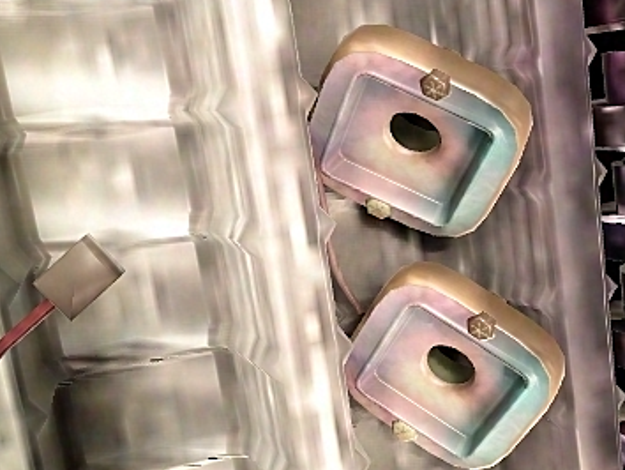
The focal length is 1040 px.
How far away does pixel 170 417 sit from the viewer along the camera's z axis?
0.13 meters

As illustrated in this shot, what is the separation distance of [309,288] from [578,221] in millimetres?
34

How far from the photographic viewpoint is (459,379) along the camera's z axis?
0.14 meters

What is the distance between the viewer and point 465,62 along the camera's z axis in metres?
0.12

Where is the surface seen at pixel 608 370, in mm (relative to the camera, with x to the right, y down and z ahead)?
(37, 17, 128)

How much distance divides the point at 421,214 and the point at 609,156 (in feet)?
0.11

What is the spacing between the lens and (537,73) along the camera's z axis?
0.395ft

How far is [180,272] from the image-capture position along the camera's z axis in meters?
0.13

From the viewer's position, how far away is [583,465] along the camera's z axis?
129 mm

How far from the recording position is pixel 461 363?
0.471ft

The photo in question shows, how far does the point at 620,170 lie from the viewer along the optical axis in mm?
133

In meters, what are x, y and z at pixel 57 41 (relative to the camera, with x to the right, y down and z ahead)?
(-0.030, -0.023, 0.124)

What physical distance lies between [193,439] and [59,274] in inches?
2.29

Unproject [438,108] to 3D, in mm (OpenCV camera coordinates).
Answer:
(14, -14, 116)

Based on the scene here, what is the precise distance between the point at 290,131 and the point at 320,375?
0.03 meters

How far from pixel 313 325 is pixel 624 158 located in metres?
0.06

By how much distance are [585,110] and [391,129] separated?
0.079 feet

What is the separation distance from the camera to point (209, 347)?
0.13 m
